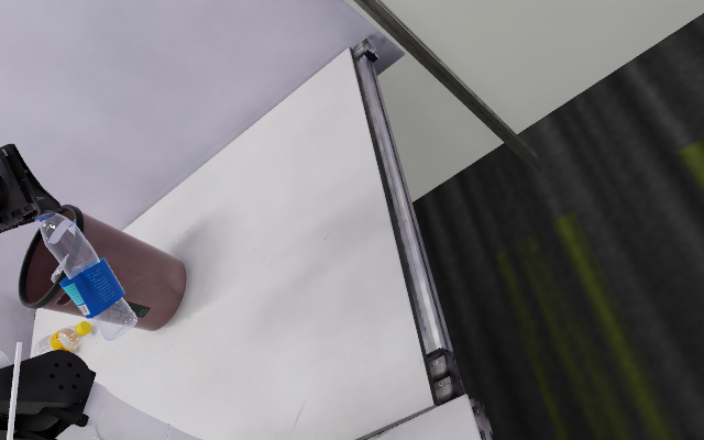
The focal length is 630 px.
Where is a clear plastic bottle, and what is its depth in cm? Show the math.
Location: (105, 301)
Edges: (63, 289), (104, 257)
Apparent span = sqrt((104 - 63)^2 + (289 - 257)^2) = 52 px
True span: about 7.4 cm
Depth = focal length * true span / apparent span = 630 * 7.4 / 52 = 89.7 cm
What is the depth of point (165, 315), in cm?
125.1
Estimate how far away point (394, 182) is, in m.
1.024
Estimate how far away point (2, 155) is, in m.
0.816
